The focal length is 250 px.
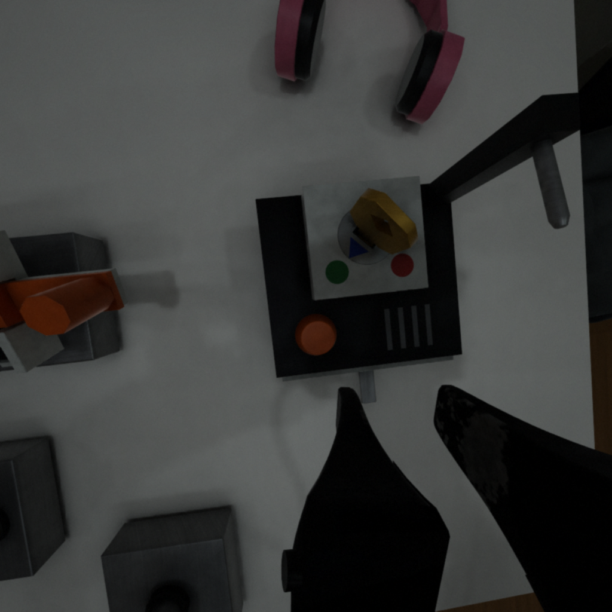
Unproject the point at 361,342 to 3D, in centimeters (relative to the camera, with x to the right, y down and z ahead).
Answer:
(3.2, 2.1, 14.5)

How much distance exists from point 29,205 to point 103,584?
298 mm

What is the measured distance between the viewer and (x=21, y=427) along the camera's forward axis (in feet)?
0.628

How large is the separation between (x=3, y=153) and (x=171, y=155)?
11.7 centimetres

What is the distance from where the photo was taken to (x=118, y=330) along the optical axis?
192 millimetres

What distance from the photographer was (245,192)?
192 mm

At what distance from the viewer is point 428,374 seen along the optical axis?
8.19 inches

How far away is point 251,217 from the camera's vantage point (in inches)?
7.60

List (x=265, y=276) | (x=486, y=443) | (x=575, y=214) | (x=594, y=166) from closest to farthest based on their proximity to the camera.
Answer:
(x=486, y=443) → (x=265, y=276) → (x=575, y=214) → (x=594, y=166)

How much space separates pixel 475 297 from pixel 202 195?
0.757 feet

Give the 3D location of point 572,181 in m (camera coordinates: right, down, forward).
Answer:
(0.218, -0.102, 0.206)

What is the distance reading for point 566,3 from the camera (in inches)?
7.81

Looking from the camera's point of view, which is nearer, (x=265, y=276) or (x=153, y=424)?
(x=265, y=276)

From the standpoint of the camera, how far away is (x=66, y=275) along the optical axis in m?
0.127

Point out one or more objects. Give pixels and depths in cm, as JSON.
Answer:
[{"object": "black box", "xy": [308, 280], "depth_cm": 14.1}, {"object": "phone stand", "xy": [58, 320], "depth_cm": 10.3}, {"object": "headphones", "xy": [424, 65], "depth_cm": 15.3}, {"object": "key", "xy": [375, 231], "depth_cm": 11.1}]

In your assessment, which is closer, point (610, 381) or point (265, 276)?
point (265, 276)

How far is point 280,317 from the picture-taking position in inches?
5.57

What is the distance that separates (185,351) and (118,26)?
0.784ft
